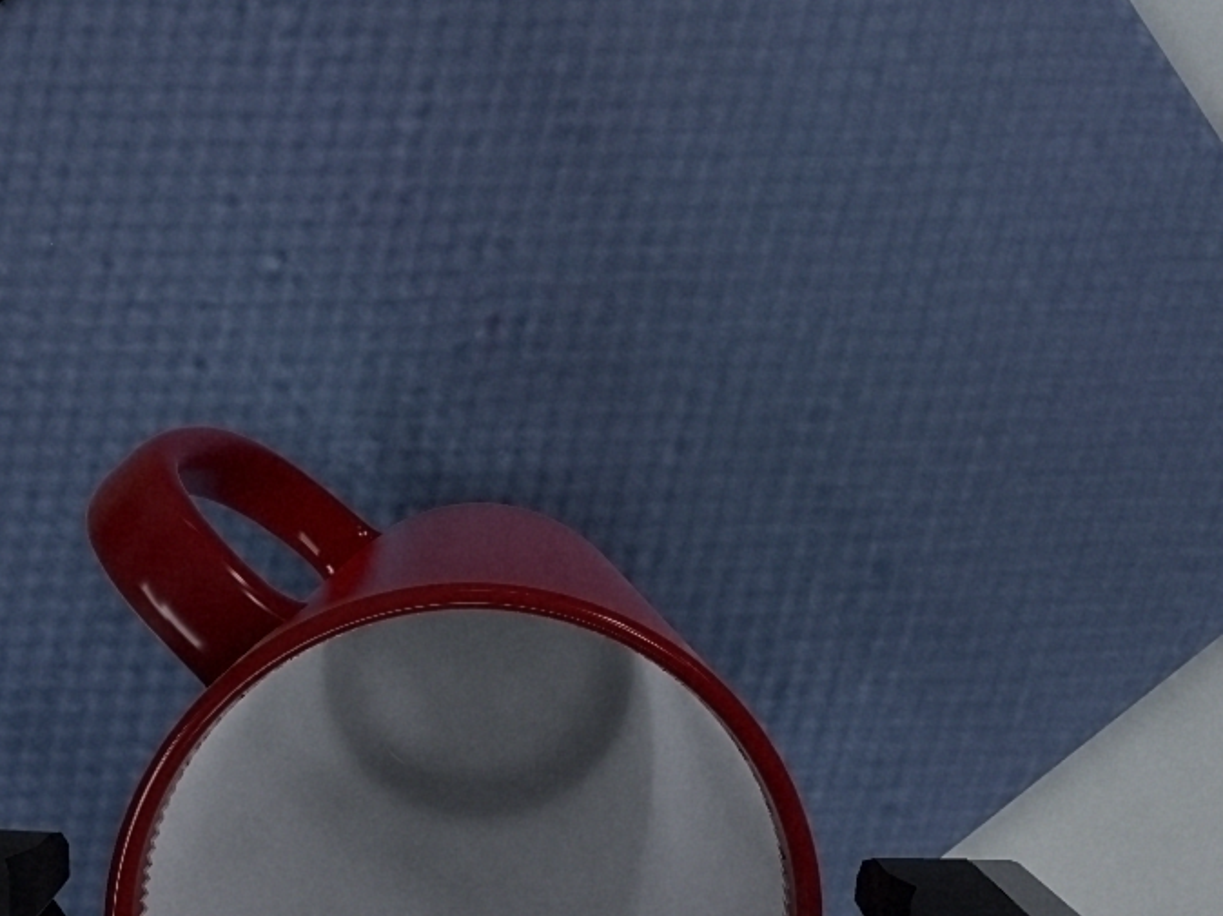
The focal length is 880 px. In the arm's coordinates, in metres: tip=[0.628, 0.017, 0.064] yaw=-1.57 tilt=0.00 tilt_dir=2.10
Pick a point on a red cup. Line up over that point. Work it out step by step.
Red cup: at (467, 871)
Going straight down, the gripper lands at: (480, 661)
Offset right in the image ≈ -0.001 m
Offset up in the image ≈ -0.030 m
Image right, in the arm's axes = (cos(yaw), sin(yaw)) = (cos(-1.57), sin(-1.57)) = (0.001, -1.000)
Image up, in the arm's axes = (-sin(yaw), cos(yaw)) = (1.000, 0.001)
Move = offset right · image right + offset up · image up = -0.001 · (0.001, -1.000) + (-0.030) · (1.000, 0.001) = (-0.030, 0.001) m
Goal = tip + move = (0.628, 0.017) + (-0.030, 0.001) = (0.598, 0.018) m
Length of the move = √((-0.030)² + 0.001²) = 0.030 m
Lined up before the move (within 0.02 m)? 0.030 ≥ 0.02, so no
